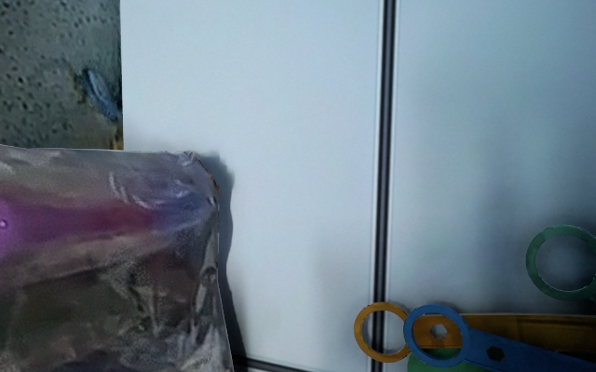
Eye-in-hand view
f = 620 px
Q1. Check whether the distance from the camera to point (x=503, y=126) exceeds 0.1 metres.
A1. Yes

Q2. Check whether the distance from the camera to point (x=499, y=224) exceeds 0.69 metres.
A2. No

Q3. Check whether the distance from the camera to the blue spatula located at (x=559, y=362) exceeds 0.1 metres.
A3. Yes

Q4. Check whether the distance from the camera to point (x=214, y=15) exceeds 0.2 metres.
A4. Yes

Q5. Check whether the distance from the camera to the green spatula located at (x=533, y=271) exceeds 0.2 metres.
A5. Yes

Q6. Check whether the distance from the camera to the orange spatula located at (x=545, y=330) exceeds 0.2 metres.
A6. Yes

